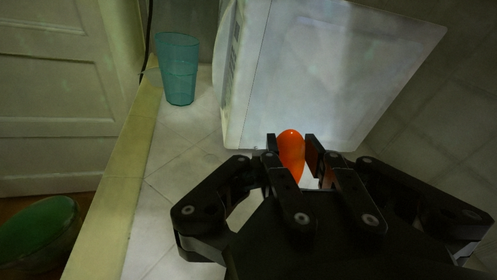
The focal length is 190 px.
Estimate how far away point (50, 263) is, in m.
0.848
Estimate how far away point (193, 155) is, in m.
0.350
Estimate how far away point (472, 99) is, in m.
0.307
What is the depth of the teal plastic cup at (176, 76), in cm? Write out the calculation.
Real size ~ 15.8 cm
Edge pixels: (176, 32), (176, 105)
Size in the image = 105 - 32 = 73 px
Distance = focal length * real size / size in the image = 190 * 15.8 / 73 = 41.1 cm
